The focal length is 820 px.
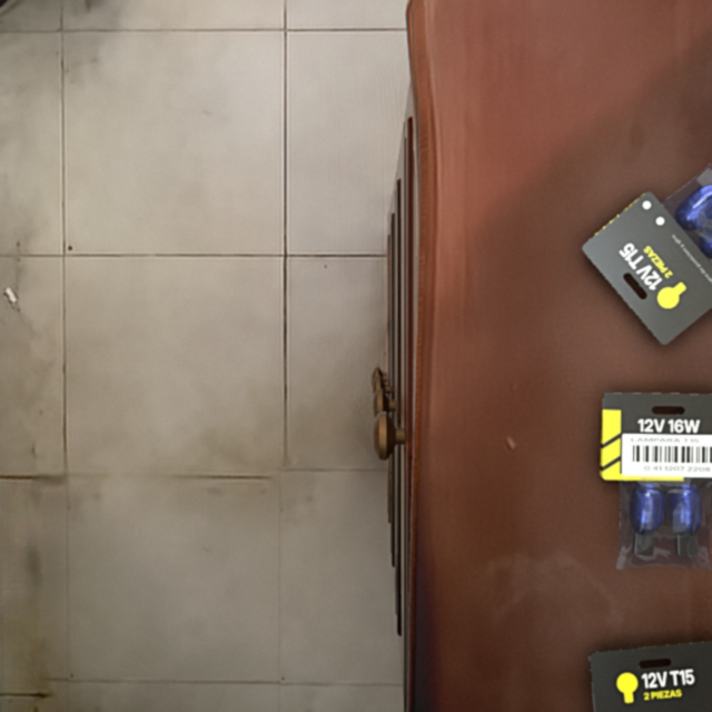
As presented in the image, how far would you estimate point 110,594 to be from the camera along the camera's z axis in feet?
4.098

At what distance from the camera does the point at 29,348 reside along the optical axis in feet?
4.066

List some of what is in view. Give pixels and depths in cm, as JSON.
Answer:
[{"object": "packet", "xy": [681, 454], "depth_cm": 36.6}]

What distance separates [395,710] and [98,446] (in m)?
0.606

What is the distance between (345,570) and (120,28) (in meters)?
0.883

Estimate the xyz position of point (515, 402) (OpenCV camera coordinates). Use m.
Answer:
(0.074, 0.021, 0.376)

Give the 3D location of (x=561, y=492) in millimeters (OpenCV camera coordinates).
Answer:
(95, 63, 377)

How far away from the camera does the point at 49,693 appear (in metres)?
1.255

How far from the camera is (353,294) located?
1.228 meters

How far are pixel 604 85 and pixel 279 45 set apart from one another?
0.941 metres

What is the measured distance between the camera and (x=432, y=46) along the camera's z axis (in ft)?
1.221

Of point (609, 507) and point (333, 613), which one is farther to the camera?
point (333, 613)

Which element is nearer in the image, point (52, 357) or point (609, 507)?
point (609, 507)

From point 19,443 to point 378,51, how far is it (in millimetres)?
802

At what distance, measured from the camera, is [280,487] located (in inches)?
48.79

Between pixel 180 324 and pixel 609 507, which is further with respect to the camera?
pixel 180 324

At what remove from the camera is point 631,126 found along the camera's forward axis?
37.1 cm

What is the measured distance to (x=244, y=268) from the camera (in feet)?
4.035
